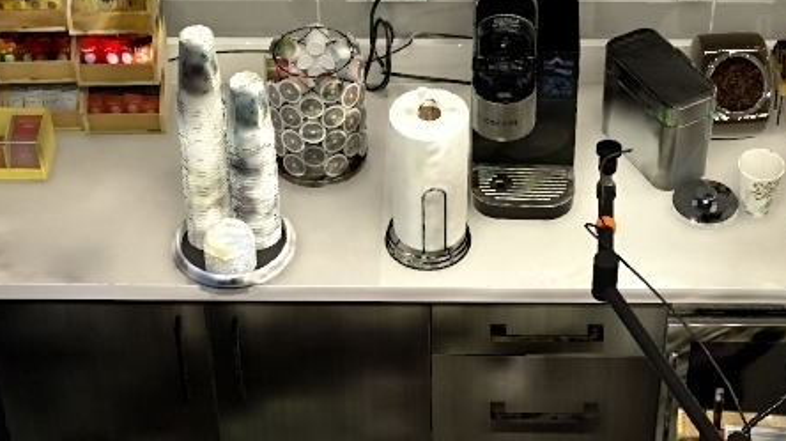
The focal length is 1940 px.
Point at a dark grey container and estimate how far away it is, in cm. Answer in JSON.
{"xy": [652, 110], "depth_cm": 371.0}
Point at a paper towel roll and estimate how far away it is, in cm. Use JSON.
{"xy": [431, 146], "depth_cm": 344.2}
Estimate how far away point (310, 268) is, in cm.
364.4
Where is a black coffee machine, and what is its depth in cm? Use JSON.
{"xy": [539, 82], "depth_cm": 366.5}
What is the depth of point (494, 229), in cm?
371.9
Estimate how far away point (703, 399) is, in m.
3.726
